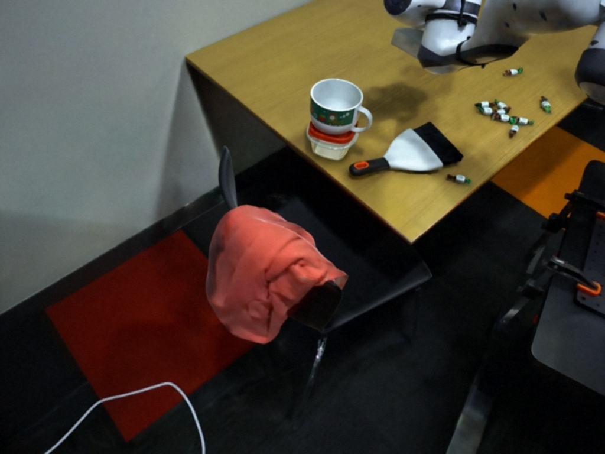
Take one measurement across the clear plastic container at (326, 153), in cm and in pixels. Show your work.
True size ≈ 10.1 cm
Endpoints: (308, 139), (349, 147)
Size in pixels = √((349 − 308)² + (147 − 139)²) = 42 px
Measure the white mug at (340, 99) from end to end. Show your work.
True size ≈ 13.3 cm
Endpoints: (340, 79), (340, 134)
Size in pixels = 134 − 79 = 55 px
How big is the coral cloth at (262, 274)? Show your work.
True size ≈ 24.1 cm
Endpoints: (217, 224), (295, 311)
Size in pixels = √((295 − 217)² + (311 − 224)²) = 117 px
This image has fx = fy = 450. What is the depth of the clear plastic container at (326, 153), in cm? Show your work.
Depth = focal length × true size / size in pixels = 450 × 10.1 / 42 = 108.2 cm
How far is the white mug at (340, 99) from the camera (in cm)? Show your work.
Depth = focal length × true size / size in pixels = 450 × 13.3 / 55 = 108.8 cm
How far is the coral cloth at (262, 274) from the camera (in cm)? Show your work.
Depth = focal length × true size / size in pixels = 450 × 24.1 / 117 = 92.7 cm
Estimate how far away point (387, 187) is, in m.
1.094
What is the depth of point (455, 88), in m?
1.339
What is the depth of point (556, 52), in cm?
147.4
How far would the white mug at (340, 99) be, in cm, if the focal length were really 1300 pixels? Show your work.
Depth = focal length × true size / size in pixels = 1300 × 13.3 / 55 = 314.4 cm
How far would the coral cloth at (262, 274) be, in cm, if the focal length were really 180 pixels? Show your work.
Depth = focal length × true size / size in pixels = 180 × 24.1 / 117 = 37.1 cm
